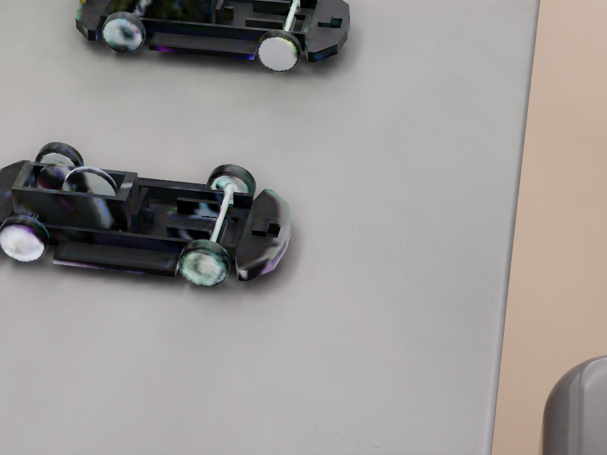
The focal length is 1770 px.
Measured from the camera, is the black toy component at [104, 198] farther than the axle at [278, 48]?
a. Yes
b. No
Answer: b. No
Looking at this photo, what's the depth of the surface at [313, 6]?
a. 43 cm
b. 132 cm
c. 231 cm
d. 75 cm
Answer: a. 43 cm
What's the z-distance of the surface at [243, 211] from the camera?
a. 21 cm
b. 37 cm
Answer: b. 37 cm
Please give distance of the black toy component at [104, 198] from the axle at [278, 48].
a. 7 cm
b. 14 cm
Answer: a. 7 cm
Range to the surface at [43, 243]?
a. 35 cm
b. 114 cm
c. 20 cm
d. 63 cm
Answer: a. 35 cm
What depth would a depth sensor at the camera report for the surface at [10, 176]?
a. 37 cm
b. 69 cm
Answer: a. 37 cm
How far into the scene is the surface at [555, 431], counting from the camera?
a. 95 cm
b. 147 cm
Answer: a. 95 cm
